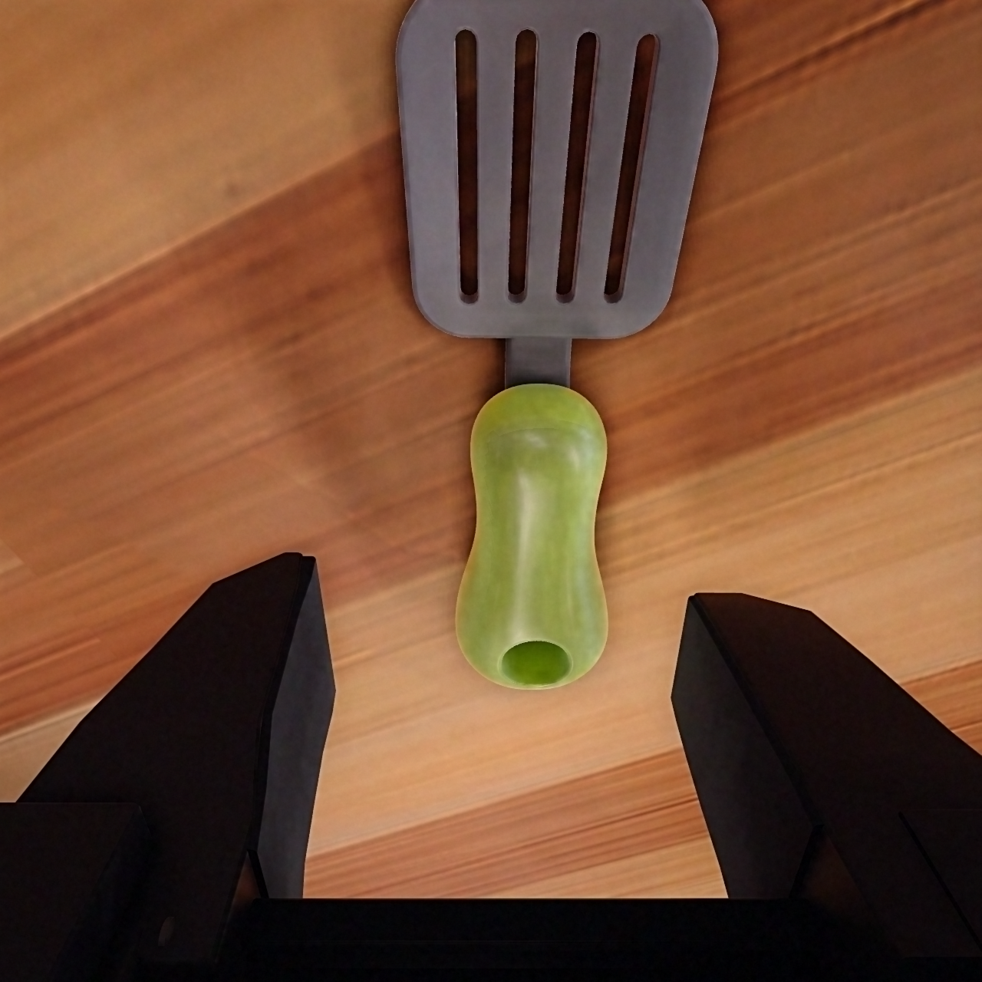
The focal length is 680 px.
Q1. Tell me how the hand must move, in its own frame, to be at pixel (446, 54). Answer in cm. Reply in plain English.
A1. Measured from the fingertips in the gripper's own frame, pixel (446, 54) lies 0.6 cm left, 6.6 cm up and 1.3 cm forward.

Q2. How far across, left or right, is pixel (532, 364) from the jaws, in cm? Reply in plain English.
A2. Approximately 0.4 cm right.

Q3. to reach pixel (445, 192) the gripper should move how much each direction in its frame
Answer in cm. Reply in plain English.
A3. Roughly 0.7 cm left, 5.2 cm up and 1.6 cm forward.

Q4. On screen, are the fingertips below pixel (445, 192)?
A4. Yes.

